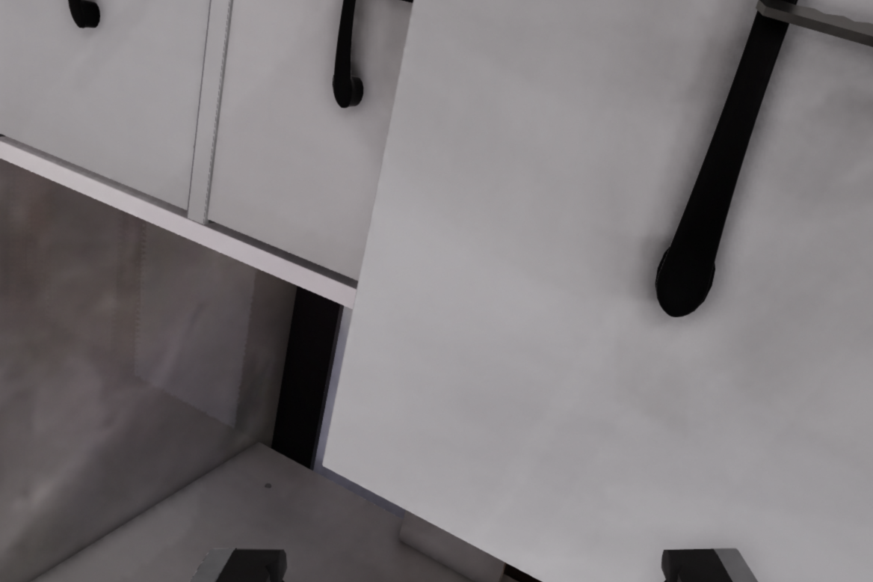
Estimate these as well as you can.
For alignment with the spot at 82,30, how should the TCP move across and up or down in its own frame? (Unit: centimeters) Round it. Left by 24 centimeters, then up by 15 centimeters
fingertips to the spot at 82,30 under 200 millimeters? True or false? False
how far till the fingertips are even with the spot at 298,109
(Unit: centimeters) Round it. About 25 centimeters
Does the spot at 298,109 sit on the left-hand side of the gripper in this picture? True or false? True
